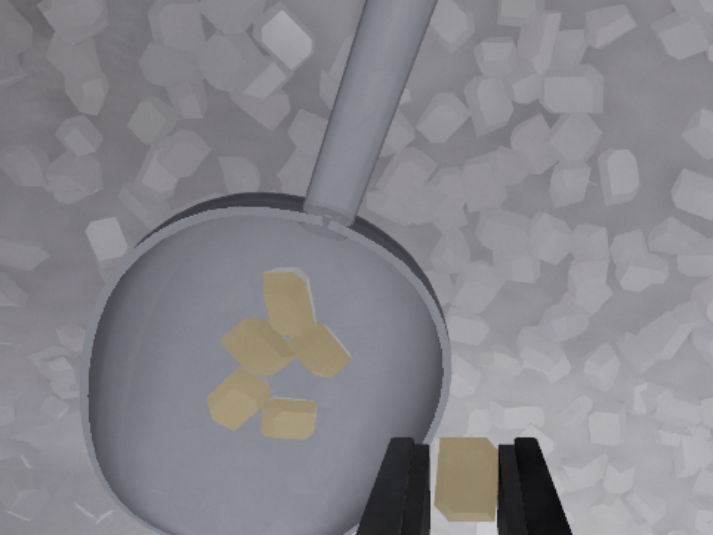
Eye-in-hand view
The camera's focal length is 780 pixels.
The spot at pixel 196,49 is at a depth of 18.5 centimeters.
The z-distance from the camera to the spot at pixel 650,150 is 18.3 centimeters.
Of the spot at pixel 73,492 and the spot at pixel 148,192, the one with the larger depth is the spot at pixel 73,492.
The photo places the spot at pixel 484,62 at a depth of 18.3 centimeters.
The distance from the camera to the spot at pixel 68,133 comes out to 19.7 centimeters.
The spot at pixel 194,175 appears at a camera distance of 20.6 centimeters.
